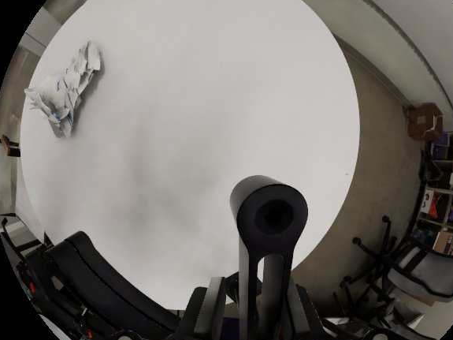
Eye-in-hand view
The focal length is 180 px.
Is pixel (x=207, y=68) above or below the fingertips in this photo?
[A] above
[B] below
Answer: A
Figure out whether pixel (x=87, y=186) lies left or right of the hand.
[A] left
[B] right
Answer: A
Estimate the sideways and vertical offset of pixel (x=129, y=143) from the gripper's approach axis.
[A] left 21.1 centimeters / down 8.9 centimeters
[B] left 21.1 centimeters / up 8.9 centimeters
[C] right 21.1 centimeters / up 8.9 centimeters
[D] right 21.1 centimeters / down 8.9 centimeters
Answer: B
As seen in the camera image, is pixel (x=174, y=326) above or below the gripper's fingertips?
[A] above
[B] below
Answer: B
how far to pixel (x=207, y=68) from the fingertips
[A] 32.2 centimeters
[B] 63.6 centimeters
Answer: A
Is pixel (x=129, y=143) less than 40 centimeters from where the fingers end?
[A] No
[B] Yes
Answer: B
